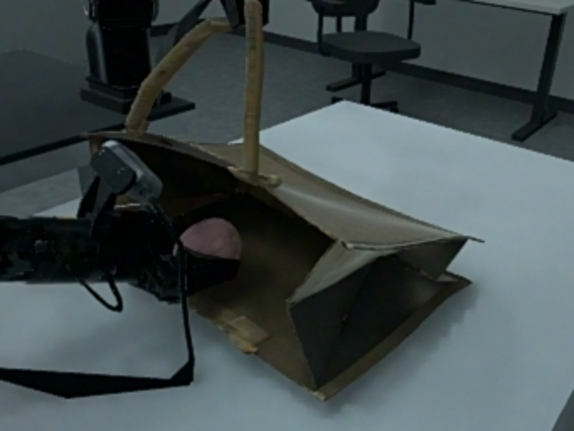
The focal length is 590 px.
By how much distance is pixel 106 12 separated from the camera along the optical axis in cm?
89.2

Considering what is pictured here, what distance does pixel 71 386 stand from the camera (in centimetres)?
52.6

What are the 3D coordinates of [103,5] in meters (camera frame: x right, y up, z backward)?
(-0.254, 0.296, -0.884)

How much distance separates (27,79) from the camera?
1.077m

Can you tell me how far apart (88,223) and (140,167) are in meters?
0.066

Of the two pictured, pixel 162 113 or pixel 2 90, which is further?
pixel 2 90

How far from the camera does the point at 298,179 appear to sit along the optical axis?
77.6 centimetres

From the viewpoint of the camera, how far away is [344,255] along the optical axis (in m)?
0.491

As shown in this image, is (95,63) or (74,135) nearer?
(74,135)

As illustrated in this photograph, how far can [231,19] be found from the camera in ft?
1.683

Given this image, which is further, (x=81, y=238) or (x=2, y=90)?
(x=2, y=90)

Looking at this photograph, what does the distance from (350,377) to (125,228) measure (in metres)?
0.238

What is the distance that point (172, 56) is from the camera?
56.3 centimetres

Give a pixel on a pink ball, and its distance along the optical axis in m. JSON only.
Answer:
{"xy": [226, 236], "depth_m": 0.591}

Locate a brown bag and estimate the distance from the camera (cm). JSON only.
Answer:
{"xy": [376, 271], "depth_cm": 61.1}

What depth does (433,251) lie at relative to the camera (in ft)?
2.049

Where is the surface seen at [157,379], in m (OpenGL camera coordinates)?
(-0.110, -0.143, -0.533)

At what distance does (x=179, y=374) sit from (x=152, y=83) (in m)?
0.270

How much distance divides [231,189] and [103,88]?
0.324m
